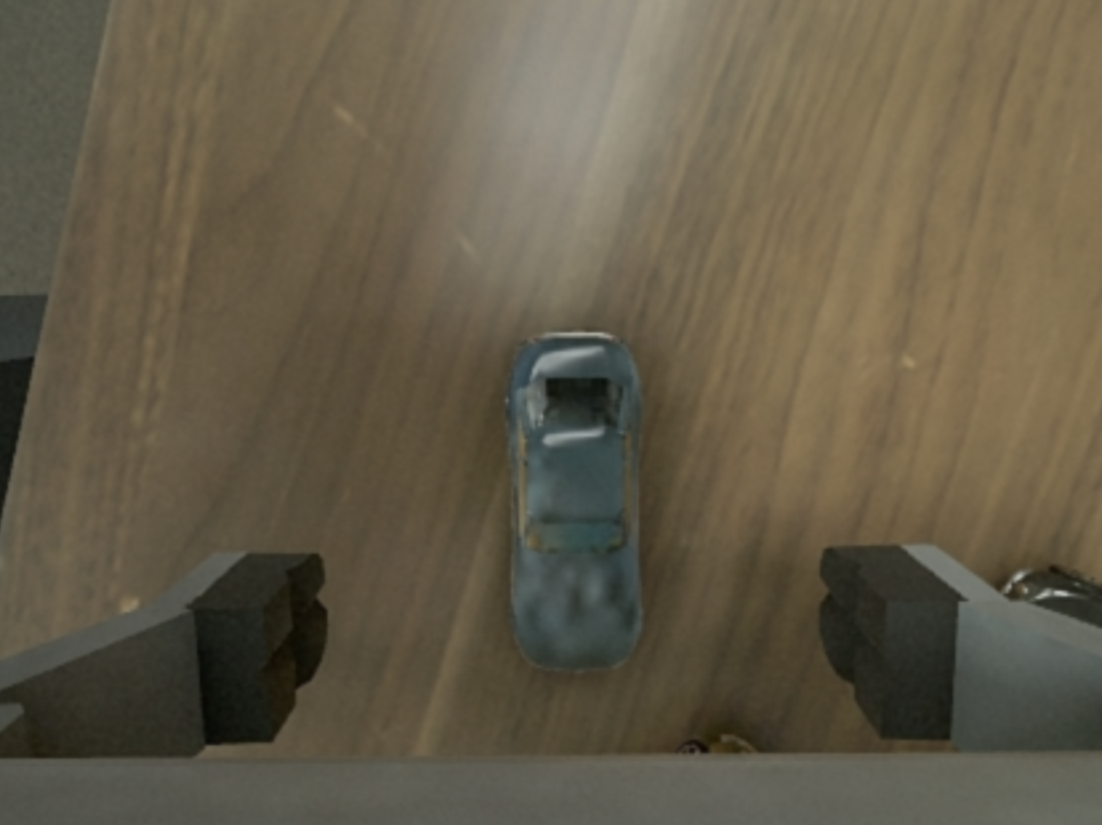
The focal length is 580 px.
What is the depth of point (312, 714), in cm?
13.8
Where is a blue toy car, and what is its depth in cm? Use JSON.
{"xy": [597, 461], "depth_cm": 11.0}
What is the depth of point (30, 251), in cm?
100.7
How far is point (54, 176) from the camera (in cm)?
99.5
